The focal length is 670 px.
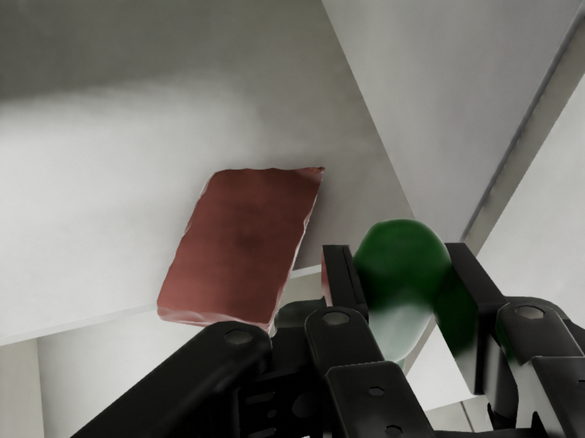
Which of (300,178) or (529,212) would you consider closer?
(529,212)

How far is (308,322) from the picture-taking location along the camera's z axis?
126 mm

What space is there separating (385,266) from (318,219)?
34.3 cm

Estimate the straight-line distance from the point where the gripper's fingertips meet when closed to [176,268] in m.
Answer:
0.280

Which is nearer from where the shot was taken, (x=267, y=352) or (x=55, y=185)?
(x=267, y=352)

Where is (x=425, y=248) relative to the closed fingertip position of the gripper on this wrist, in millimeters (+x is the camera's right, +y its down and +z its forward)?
(4, -9, -25)

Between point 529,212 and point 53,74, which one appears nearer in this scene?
point 529,212

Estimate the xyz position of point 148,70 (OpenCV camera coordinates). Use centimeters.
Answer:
(-12.1, -12.4, 56.2)

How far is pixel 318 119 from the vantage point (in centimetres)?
54.1

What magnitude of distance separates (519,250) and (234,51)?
295 mm

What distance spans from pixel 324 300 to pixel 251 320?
28.0 centimetres

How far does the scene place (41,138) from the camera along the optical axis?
1.705 feet

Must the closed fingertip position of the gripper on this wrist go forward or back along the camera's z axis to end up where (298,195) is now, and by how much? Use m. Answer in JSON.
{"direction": "forward", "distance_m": 0.295}

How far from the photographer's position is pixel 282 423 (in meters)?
0.122

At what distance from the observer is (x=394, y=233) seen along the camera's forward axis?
5.94 inches

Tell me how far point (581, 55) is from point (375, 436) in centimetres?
24.0

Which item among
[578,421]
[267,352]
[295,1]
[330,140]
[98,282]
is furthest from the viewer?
[295,1]

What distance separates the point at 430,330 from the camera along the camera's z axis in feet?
1.702

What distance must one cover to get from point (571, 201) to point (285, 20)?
319 millimetres

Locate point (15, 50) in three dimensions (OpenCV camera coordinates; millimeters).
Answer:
(-234, -142, 567)

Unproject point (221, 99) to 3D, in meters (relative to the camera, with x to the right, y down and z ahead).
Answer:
(-0.058, -0.097, 0.548)

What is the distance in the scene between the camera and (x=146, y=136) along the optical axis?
525 mm

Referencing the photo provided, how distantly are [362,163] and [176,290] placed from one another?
0.181m

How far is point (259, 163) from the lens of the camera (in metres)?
0.516

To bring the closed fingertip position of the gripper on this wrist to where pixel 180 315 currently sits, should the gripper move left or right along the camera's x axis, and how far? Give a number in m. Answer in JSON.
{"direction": "left", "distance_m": 0.097}

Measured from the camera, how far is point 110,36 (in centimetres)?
58.1

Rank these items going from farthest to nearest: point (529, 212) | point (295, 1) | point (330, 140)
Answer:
point (295, 1) → point (330, 140) → point (529, 212)
